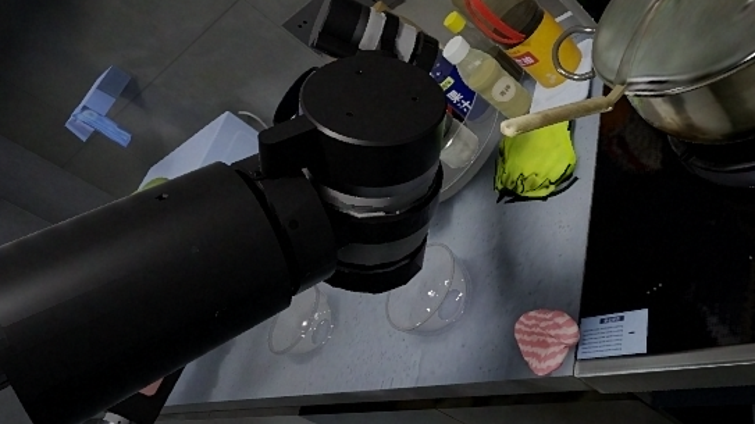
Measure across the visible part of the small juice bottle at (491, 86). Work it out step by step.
True span ≈ 5.3 cm
Endpoints: (482, 97), (506, 72)
Span in pixels = √((506 − 482)² + (97 − 72)²) = 35 px
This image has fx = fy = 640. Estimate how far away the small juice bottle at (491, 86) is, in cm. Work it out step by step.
Distance from the camera = focal length × true span / span in pixels = 640 × 5.3 / 35 = 96.9 cm
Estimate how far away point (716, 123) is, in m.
0.601
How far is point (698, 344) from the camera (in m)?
0.609
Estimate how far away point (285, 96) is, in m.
1.324
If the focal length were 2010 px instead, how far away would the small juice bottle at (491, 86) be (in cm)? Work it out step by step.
Distance from the camera = focal length × true span / span in pixels = 2010 × 5.3 / 35 = 304.4 cm
